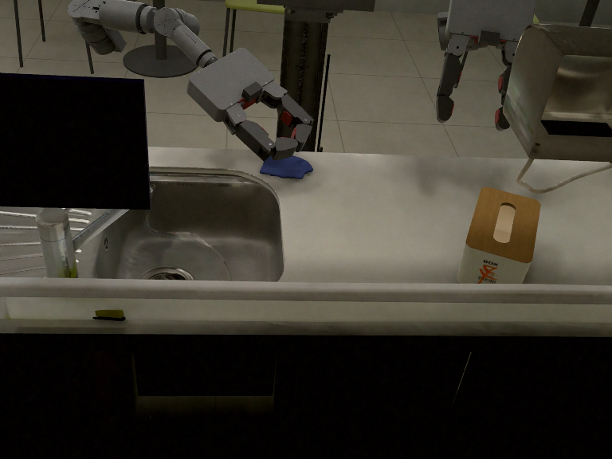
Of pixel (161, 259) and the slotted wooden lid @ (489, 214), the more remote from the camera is pixel (161, 259).
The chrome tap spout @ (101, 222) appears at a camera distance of 1.17 meters.
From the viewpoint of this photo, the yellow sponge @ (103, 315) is 1.14 meters away.
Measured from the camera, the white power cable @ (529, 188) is 1.12 meters away.
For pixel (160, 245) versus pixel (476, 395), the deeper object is pixel (160, 245).
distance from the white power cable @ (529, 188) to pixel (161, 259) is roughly 0.83 meters
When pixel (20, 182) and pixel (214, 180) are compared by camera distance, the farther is pixel (214, 180).
